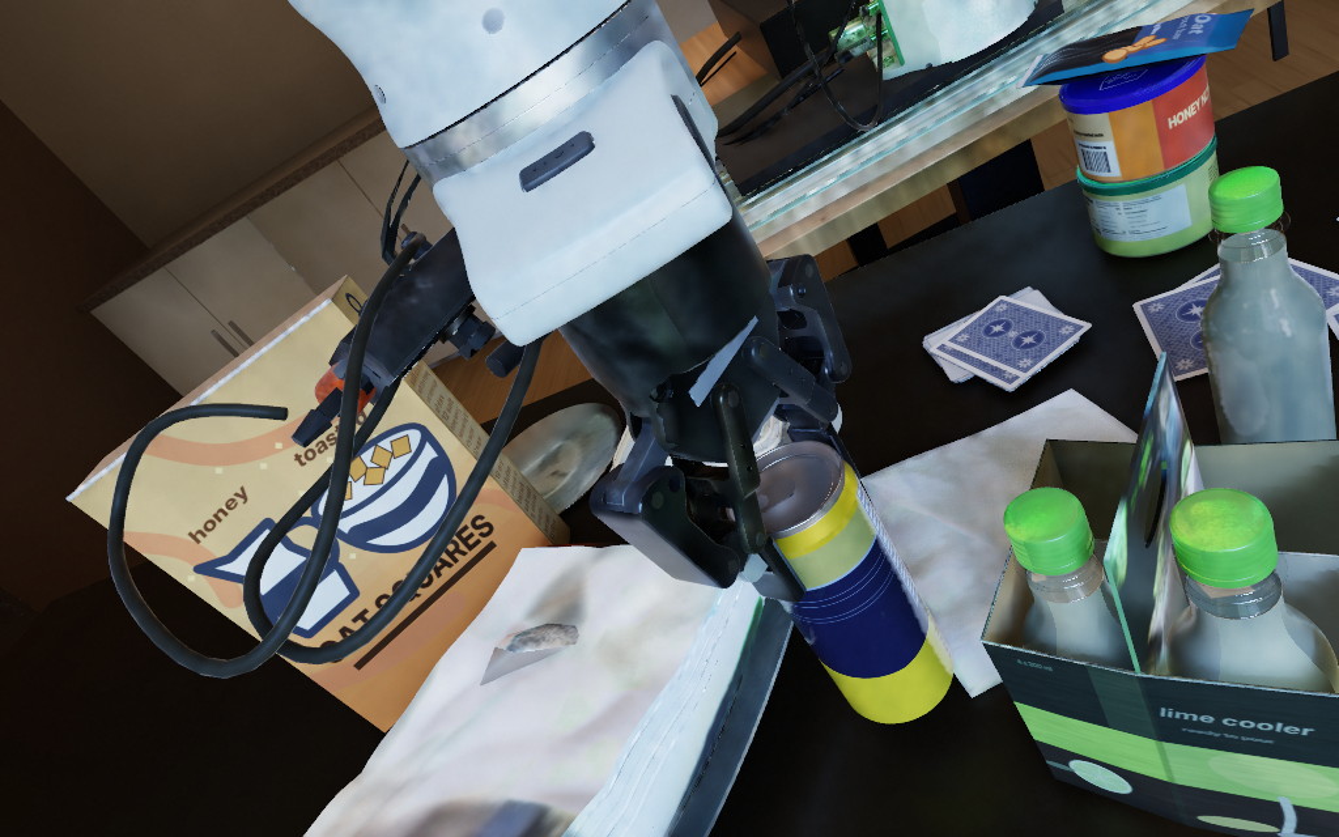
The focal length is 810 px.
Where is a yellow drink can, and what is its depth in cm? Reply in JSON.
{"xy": [799, 506], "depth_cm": 33.1}
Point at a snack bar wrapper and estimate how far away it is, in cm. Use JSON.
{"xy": [1117, 59], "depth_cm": 53.1}
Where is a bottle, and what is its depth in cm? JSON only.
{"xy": [1248, 318], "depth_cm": 37.0}
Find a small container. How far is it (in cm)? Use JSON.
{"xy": [1139, 134], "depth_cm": 53.2}
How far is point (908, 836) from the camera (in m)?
0.38
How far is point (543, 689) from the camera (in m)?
0.45
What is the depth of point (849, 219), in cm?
82.0
